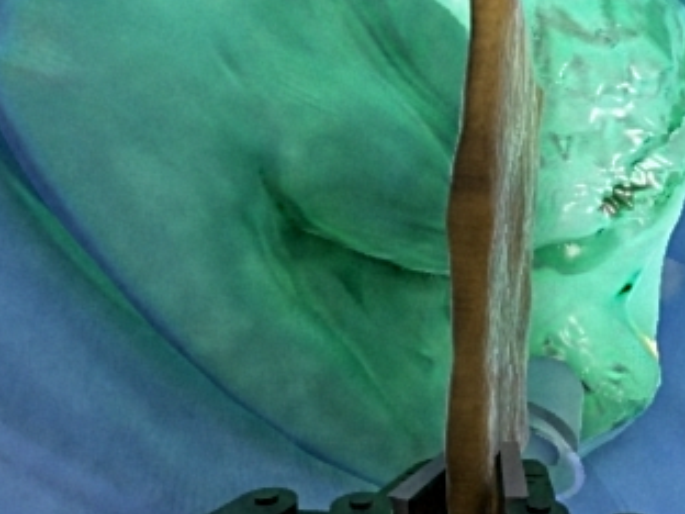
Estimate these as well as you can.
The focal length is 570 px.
Pixel x=422, y=75 sits deeper in the scene than pixel x=69, y=499, by 9.0 centimetres.
The z-distance from the camera to the brown sponge seen at x=499, y=233 is 11.9 centimetres.
Measured from the camera, pixel x=615, y=135 is 21.5 centimetres away.
Of pixel x=372, y=247 and pixel x=486, y=194, the more remote from the camera is pixel x=372, y=247.
